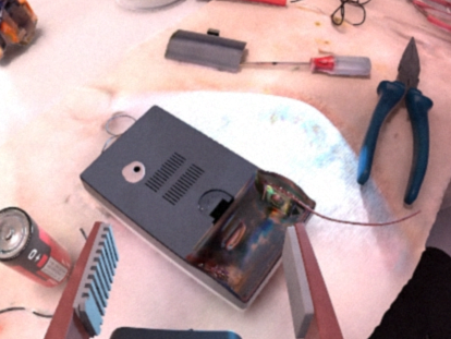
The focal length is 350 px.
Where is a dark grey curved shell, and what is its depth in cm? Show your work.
Location: (202, 55)
Edges: (167, 42), (242, 54)
Size in pixels = sqrt((242 - 167)**2 + (54 - 42)**2) = 76 px
Actual size ~ 6.9 cm
Distance from the camera = focal length * actual size / size in pixels = 350 * 6.9 / 76 = 31.8 cm
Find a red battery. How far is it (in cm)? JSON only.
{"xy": [12, 229], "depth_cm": 16.2}
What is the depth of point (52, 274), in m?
0.19
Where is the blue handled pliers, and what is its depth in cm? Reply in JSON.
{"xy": [392, 97], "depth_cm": 26.5}
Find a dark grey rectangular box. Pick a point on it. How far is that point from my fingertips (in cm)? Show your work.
Where the fingertips would meet: pixel (198, 242), depth ~ 13.8 cm
Dark grey rectangular box: pixel (198, 195), depth ~ 20.1 cm
Forward = object depth - fingertip depth = 20.1 - 13.8 = 6.3 cm
Right of the fingertips ~ -0.3 cm
Down from the fingertips ~ -1.2 cm
Total distance = sqrt(forward**2 + right**2 + down**2) = sqrt(6.3**2 + (-0.3)**2 + (-1.2)**2) = 6.4 cm
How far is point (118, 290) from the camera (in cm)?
20.2
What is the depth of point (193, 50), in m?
0.31
